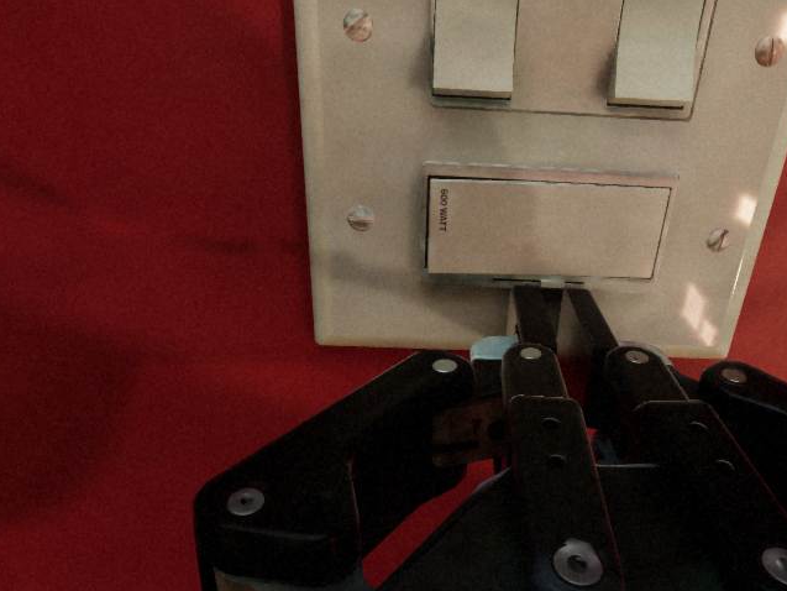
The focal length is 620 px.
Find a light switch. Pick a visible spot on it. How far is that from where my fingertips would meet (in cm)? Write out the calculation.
Where the fingertips would meet: at (546, 317), depth ≈ 17.3 cm
Light switch: at (651, 19), depth ≈ 13.9 cm
Forward = object depth − fingertip depth = 13.9 − 17.3 = -3.4 cm
Right of the fingertips ≈ 1.9 cm
Down from the fingertips ≈ -6.7 cm
Total distance = √(forward² + right² + down²) = √((-3.4)² + 1.9² + (-6.7)²) = 7.7 cm
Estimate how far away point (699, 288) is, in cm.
17.3
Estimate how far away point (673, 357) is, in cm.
19.2
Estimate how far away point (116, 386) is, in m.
0.190
